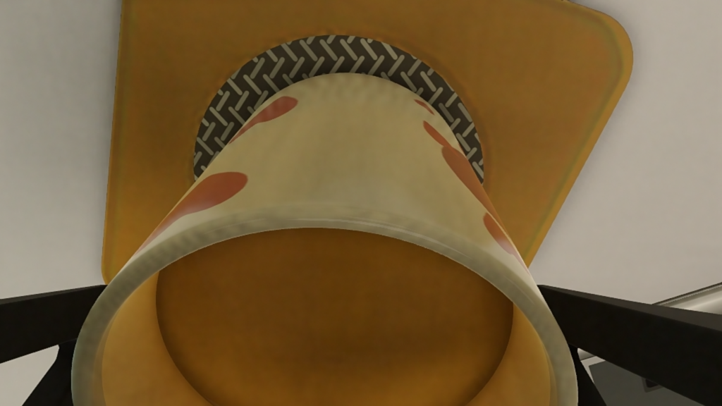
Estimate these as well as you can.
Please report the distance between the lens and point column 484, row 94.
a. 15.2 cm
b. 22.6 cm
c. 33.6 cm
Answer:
a. 15.2 cm
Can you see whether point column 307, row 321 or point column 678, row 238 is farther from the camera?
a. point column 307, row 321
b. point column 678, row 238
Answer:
b. point column 678, row 238
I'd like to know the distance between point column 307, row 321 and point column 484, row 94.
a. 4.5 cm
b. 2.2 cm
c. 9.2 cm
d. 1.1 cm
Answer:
c. 9.2 cm
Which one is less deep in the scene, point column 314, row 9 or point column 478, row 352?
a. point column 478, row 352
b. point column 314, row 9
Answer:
a. point column 478, row 352
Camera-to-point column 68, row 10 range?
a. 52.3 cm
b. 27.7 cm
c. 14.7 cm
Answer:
c. 14.7 cm
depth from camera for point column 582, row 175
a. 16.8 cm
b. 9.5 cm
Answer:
a. 16.8 cm
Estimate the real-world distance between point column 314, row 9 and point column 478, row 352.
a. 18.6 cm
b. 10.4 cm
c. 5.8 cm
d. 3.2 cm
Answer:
b. 10.4 cm
